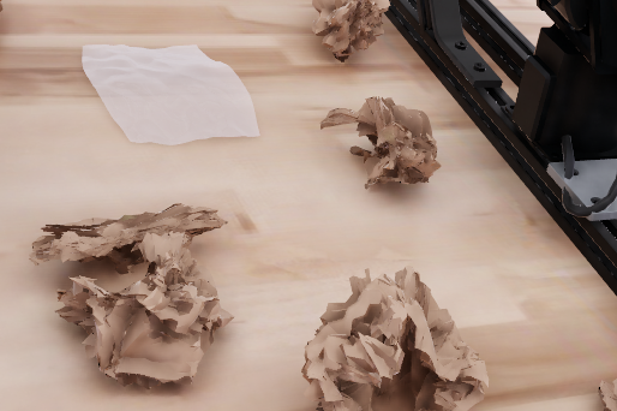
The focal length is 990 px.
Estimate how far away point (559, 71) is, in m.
0.545
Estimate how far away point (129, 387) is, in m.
0.406
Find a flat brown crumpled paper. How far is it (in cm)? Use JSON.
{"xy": [78, 243], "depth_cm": 42.8}
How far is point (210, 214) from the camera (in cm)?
47.2
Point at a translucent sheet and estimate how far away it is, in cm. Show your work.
Pixel: (183, 107)
Edge pixels: (98, 94), (249, 94)
Span in pixels = 249 - 98 = 151 px
Actual span ~ 8.6 cm
Distance = focal length * actual span / span in pixels = 990 * 8.6 / 151 = 56.4 cm
